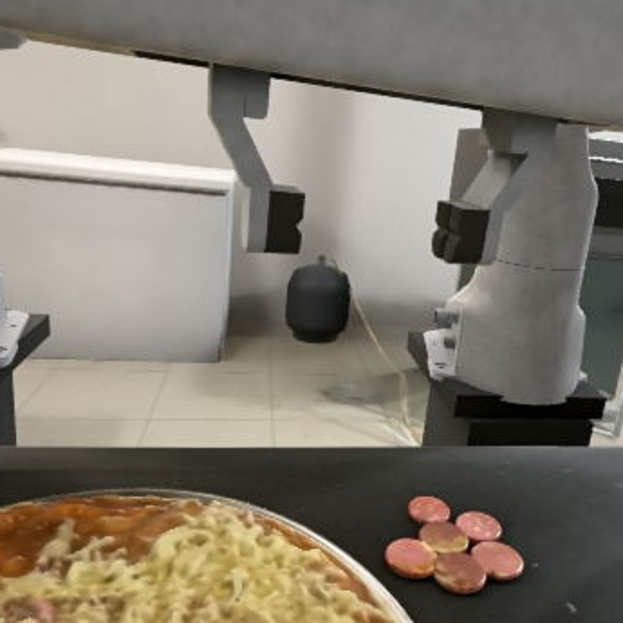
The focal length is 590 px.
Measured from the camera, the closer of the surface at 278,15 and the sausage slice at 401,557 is the surface at 278,15.
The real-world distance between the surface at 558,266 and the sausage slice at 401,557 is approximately 33 cm.
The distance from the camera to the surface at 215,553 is 35 cm.
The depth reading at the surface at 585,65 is 15 cm.
